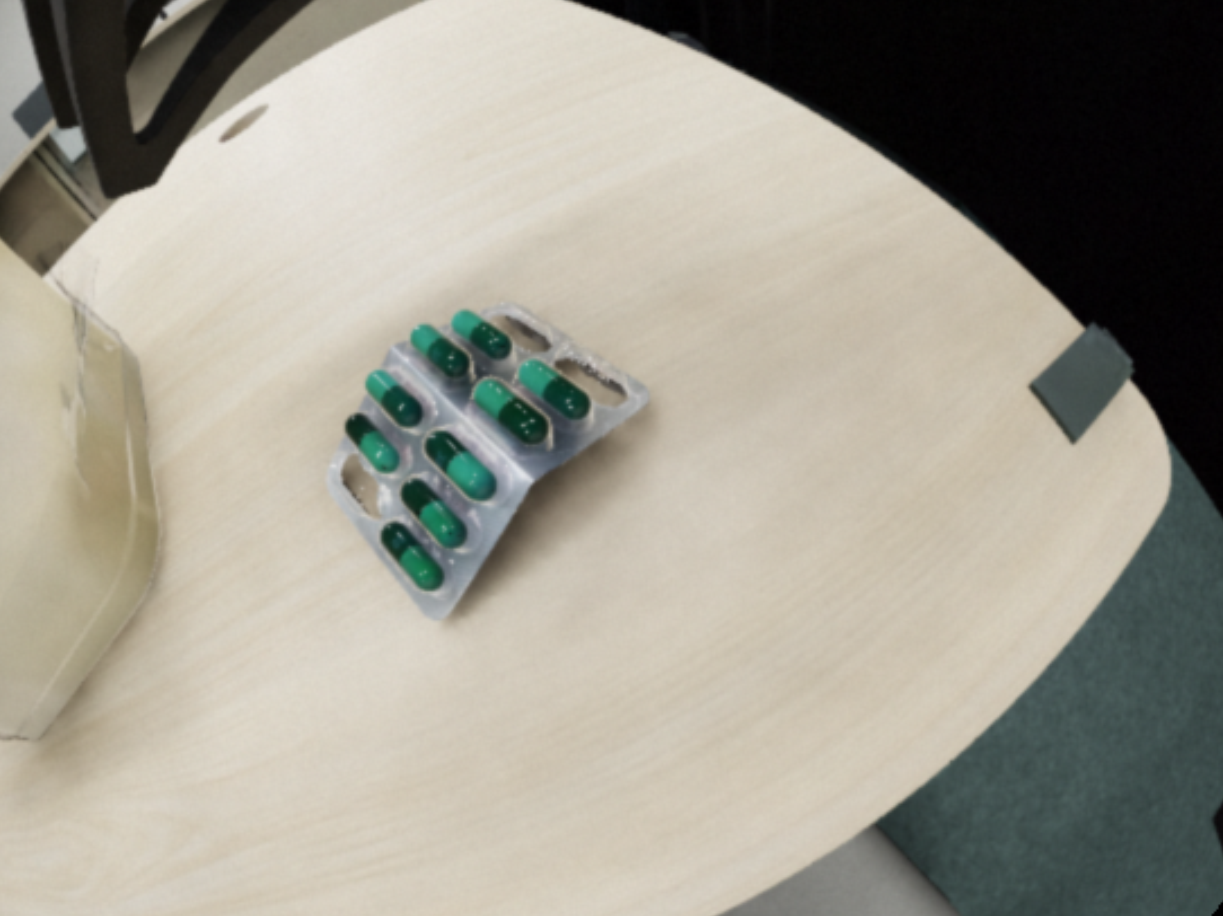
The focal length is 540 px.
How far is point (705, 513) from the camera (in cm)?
11.5
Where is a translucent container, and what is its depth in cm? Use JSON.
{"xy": [104, 468], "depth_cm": 12.4}
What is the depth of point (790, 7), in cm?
86.6
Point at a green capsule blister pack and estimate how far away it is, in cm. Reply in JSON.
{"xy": [493, 423], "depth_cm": 11.1}
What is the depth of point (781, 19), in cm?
90.8
